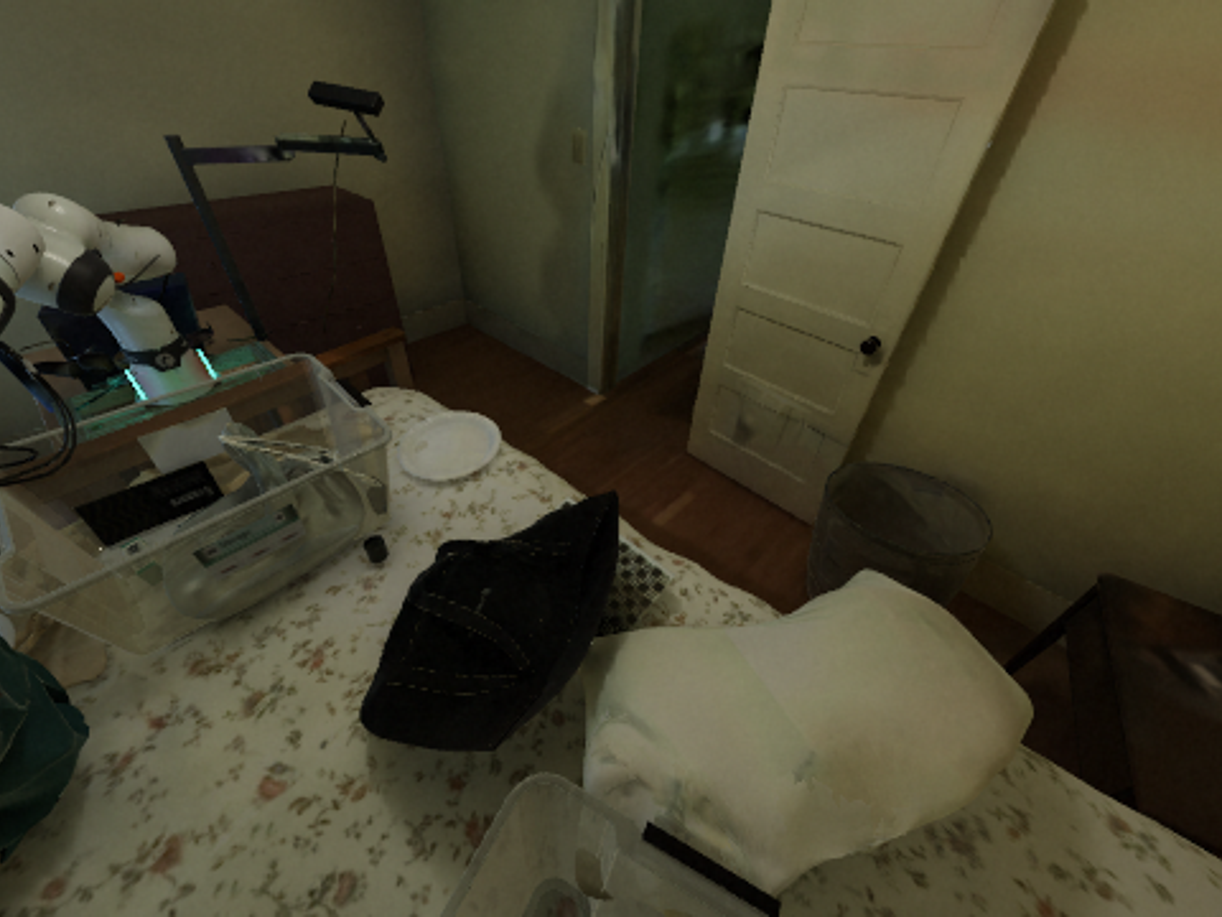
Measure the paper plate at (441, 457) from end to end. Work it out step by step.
Actual size: about 25.2 cm
Opposite edges: (397, 447), (498, 447)
Apparent size = 498 - 397 = 101 px
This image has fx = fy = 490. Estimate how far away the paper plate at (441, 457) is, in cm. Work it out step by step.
Depth = focal length * actual size / apparent size = 490 * 25.2 / 101 = 122.3 cm
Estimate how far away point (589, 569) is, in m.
0.820
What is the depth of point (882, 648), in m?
0.689
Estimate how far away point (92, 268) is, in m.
0.801
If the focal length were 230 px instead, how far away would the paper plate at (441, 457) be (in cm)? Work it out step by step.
Depth = focal length * actual size / apparent size = 230 * 25.2 / 101 = 57.4 cm
